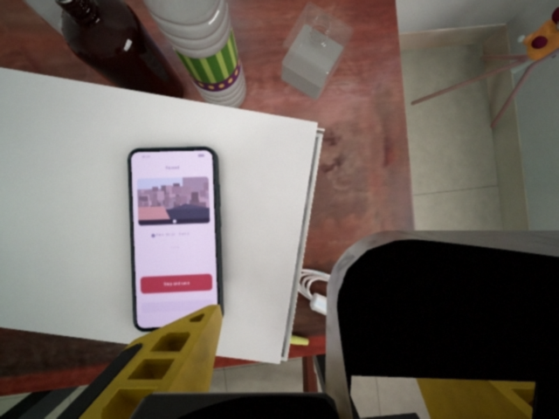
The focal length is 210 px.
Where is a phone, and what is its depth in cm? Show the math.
Position in the image: (186, 267)
Endpoints: (130, 240), (221, 237)
Apparent size = √((221 - 130)² + (240 - 237)²) = 91 px
Real size ≈ 7.7 cm
Depth = focal length · real size / apparent size = 210 · 7.7 / 91 = 17.8 cm
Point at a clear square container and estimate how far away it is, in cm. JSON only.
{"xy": [318, 37], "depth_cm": 24.0}
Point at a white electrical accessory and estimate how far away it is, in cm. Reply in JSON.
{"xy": [318, 301], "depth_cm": 29.4}
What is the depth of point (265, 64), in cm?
31.9
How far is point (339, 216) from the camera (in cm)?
32.2
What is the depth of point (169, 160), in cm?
17.7
